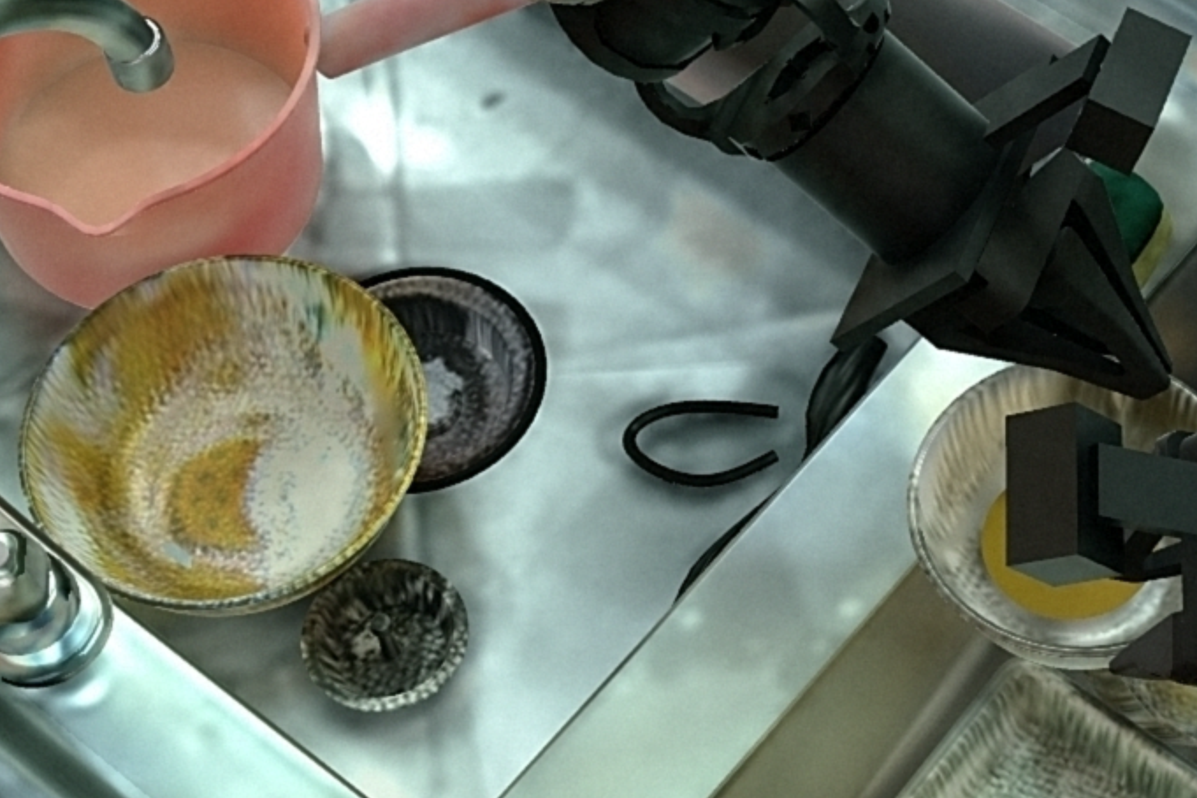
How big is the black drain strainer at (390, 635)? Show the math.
Actual span ~ 7.1 cm
Opposite edges: (301, 635), (469, 635)
Apparent span = 469 - 301 = 168 px
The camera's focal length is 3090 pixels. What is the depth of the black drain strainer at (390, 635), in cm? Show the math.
Depth = focal length * actual span / apparent span = 3090 * 7.1 / 168 = 130.6 cm
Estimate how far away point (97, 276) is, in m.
1.35
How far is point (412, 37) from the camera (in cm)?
133.0
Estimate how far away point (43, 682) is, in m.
1.09
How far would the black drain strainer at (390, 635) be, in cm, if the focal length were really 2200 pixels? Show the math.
Depth = focal length * actual span / apparent span = 2200 * 7.1 / 168 = 93.0 cm
